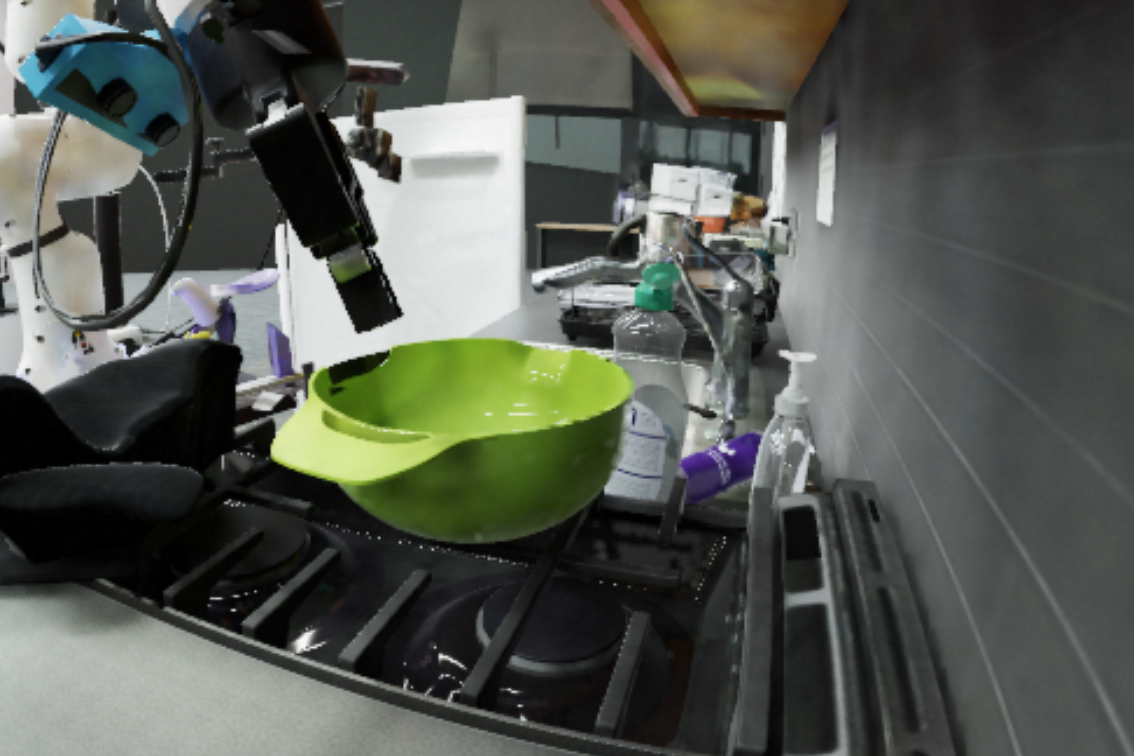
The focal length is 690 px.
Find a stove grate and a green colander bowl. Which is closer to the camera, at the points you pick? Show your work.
Stove grate: at (556, 554), depth ≈ 36.9 cm
Green colander bowl: at (486, 439), depth ≈ 30.6 cm
Depths: 30.6 < 36.9
Closer to the camera: green colander bowl
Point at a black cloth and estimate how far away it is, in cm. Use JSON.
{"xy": [115, 435], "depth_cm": 35.0}
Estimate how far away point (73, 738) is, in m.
0.225
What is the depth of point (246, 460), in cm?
58.0
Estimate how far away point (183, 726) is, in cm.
24.2
